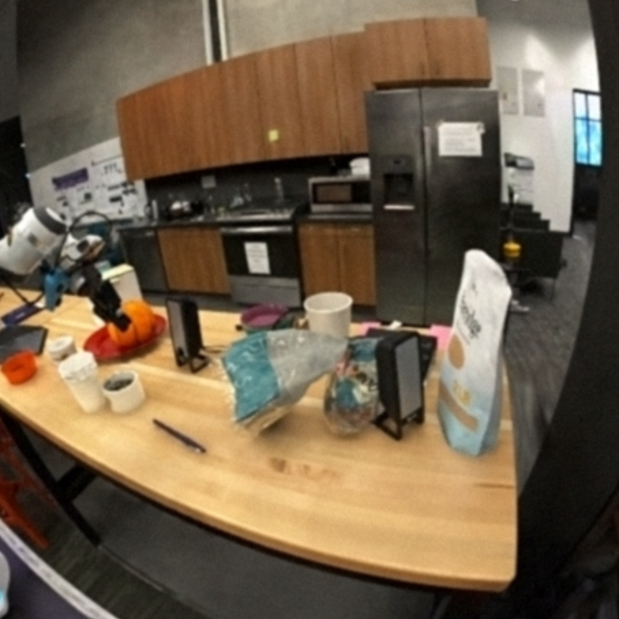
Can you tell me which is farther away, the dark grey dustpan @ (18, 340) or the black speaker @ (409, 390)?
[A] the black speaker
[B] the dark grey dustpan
B
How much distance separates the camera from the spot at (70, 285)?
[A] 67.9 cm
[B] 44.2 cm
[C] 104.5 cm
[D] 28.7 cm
A
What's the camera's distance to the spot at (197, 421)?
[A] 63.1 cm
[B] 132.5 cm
A
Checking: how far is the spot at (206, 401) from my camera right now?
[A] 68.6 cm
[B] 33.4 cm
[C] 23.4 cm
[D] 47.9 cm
A
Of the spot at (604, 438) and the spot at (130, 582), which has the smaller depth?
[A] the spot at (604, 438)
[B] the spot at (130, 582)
A
